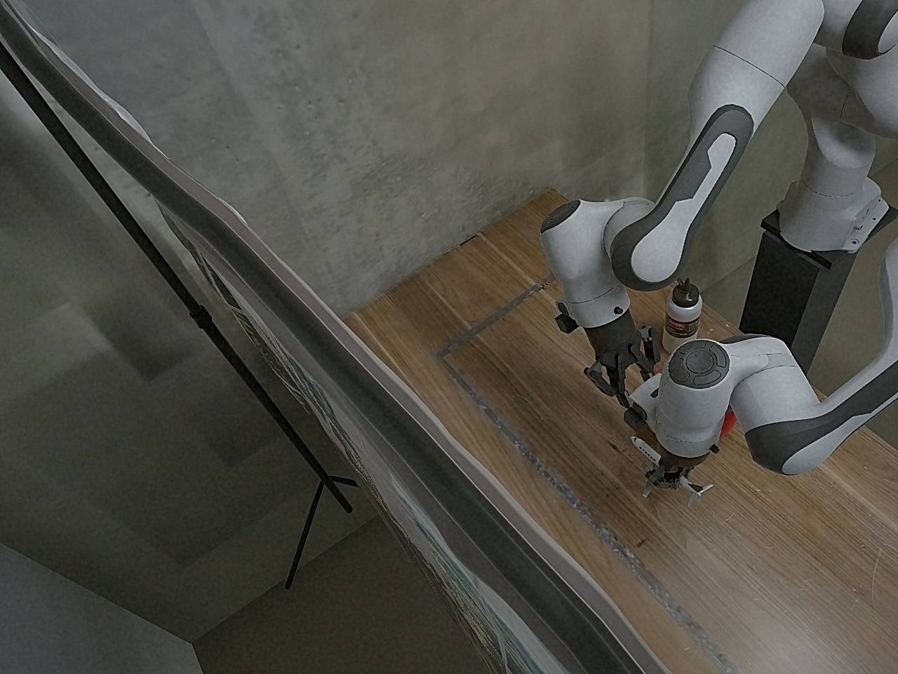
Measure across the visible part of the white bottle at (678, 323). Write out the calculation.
Physical size: about 6.1 cm
Opposite edges: (664, 321), (698, 326)
Size in the image = sqrt((698 - 664)^2 + (326 - 321)^2) = 34 px
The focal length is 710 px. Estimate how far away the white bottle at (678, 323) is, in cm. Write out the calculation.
Distance = focal length * physical size / size in the image = 710 * 6.1 / 34 = 127.4 cm
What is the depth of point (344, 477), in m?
1.983
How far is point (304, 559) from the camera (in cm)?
214.5
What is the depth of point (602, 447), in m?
1.287
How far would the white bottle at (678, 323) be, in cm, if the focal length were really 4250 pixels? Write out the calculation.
Distance = focal length * physical size / size in the image = 4250 * 6.1 / 34 = 762.5 cm
